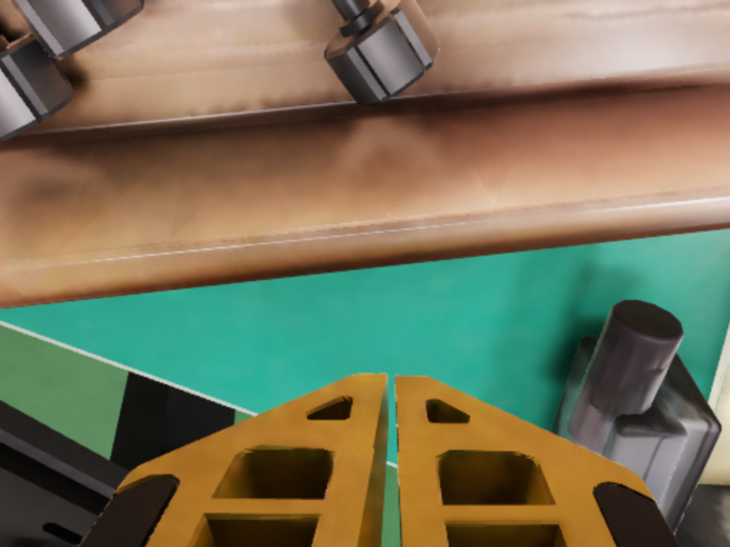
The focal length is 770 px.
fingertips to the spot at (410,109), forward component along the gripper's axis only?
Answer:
Estimated 12.7 cm.
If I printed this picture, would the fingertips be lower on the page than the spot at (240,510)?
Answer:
No.
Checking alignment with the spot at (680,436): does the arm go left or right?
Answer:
I'm going with right.
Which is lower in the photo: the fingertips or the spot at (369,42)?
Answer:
The fingertips are lower in the photo.
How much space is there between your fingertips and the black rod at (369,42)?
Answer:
I'd put it at 10.5 cm.
